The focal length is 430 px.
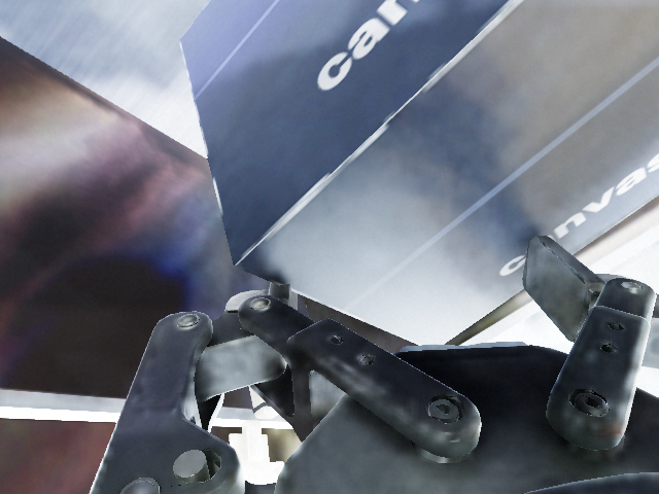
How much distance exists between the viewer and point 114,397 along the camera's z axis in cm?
22.5

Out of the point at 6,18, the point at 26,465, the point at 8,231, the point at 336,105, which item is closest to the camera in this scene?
the point at 336,105

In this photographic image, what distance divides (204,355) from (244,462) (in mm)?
207

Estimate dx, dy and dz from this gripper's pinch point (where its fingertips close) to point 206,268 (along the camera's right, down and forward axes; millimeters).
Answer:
(-131, 16, 181)

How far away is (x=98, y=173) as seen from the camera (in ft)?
1.062

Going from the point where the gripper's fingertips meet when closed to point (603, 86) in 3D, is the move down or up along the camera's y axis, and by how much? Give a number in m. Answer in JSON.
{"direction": "up", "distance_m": 0.044}

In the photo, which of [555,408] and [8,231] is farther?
[8,231]

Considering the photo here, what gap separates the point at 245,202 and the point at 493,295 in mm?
113

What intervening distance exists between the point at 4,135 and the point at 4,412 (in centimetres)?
110.4

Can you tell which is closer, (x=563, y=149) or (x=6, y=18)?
(x=563, y=149)

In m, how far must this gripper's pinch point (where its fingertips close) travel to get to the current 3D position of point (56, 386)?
0.177

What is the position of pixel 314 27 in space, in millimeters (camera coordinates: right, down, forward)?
(-5, -70, 137)

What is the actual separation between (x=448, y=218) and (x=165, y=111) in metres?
0.372

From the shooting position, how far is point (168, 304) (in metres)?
0.296

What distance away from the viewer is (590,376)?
80 mm

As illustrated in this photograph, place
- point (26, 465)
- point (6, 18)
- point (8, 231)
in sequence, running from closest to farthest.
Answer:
1. point (26, 465)
2. point (8, 231)
3. point (6, 18)

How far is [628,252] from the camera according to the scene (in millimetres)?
300

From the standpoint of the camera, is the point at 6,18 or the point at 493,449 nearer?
the point at 493,449

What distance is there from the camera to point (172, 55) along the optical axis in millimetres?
385

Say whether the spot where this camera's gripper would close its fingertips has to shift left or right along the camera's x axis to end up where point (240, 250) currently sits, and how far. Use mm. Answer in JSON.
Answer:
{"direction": "left", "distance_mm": 55}

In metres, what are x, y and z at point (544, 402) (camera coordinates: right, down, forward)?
(0.041, 0.030, 0.082)

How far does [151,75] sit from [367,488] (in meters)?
0.414

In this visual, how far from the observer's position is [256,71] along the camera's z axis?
0.151 metres

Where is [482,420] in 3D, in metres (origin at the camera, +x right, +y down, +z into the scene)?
(0.028, 0.032, 0.079)

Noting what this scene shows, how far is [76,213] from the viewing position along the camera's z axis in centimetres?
28.3

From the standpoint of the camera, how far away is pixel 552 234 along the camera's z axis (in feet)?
0.523
